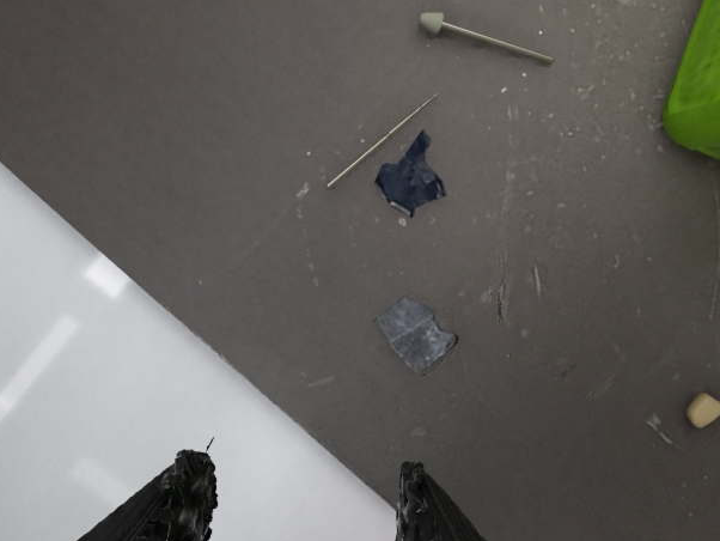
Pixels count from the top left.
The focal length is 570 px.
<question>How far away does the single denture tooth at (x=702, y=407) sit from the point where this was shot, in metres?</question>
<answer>0.194 m from the camera.</answer>
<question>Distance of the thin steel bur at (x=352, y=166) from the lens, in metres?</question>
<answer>Around 0.180 m.</answer>
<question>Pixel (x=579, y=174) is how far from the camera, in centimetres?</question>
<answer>It's about 18.7 cm away.</answer>
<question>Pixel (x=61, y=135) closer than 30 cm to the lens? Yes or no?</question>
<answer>yes</answer>
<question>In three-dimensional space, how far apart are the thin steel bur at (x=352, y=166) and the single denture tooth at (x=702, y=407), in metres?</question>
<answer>Looks like 0.144 m.</answer>
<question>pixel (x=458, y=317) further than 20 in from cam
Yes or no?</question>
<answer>no</answer>
